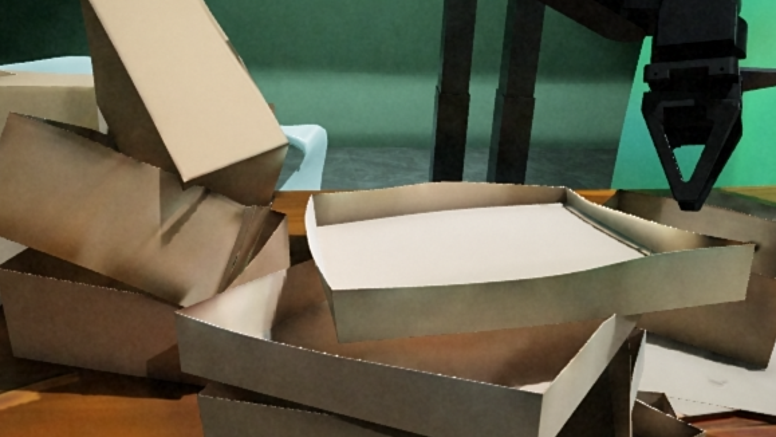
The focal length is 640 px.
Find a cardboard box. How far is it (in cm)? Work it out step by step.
Position in the image: (188, 259)
Opposite edges: (98, 273), (140, 160)
Apparent size = √((140 - 98)² + (273 - 160)²) = 121 px
Real size ≈ 7.1 cm
Depth = focal length × real size / apparent size = 640 × 7.1 / 121 = 37.6 cm
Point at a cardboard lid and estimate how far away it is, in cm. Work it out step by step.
Position in the image: (539, 254)
Opposite edges: (316, 269), (707, 235)
Apparent size = √((707 - 316)² + (269 - 235)²) = 392 px
Real size ≈ 16.5 cm
Depth = focal length × real size / apparent size = 640 × 16.5 / 392 = 26.9 cm
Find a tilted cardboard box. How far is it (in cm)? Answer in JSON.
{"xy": [150, 109], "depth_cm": 37.4}
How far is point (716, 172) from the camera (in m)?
0.522
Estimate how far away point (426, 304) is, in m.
0.212
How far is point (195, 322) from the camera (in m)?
0.246
